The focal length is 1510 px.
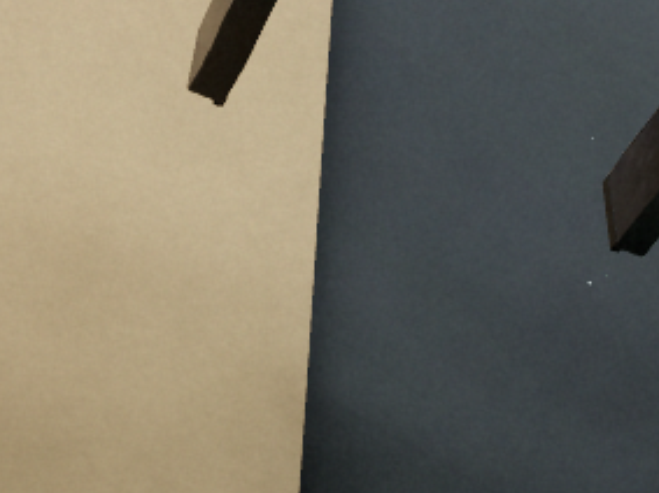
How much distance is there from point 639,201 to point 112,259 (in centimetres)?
12.0

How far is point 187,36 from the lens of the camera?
41.2 centimetres

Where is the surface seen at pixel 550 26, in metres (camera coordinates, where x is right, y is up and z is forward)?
(0.075, 0.075, 0.505)

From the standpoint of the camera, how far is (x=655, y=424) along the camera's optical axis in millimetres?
392

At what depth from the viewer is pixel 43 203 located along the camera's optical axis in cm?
34.9

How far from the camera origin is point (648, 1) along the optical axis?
0.547 m

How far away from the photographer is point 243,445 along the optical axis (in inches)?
12.79

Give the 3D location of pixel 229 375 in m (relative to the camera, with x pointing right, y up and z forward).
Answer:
(-0.022, -0.029, 0.336)

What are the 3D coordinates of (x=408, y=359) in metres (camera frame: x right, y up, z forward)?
(0.019, -0.028, 0.370)

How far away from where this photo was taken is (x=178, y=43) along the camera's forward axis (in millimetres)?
409

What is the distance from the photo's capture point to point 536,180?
44.3cm

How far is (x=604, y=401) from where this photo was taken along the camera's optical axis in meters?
0.390

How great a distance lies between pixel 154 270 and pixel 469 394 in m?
0.083

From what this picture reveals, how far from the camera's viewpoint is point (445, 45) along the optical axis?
18.53 inches
